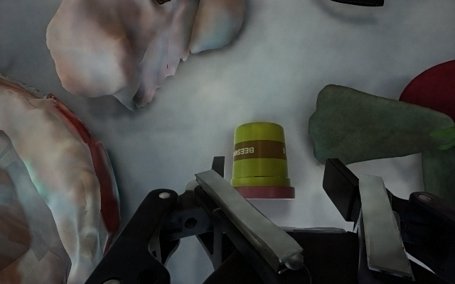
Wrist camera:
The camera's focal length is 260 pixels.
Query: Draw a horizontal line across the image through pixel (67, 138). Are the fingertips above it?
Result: no
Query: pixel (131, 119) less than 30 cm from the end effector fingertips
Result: yes
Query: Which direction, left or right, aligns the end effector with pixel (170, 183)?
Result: left
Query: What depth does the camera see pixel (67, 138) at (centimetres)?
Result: 17.5
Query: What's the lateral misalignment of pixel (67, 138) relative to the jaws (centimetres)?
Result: left: 13.8
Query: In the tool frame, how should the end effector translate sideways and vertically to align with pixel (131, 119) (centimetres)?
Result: left: 11.5 / up: 1.4
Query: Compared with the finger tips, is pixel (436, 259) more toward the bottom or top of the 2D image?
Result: bottom
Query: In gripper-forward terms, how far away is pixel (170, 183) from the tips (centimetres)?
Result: 4.0
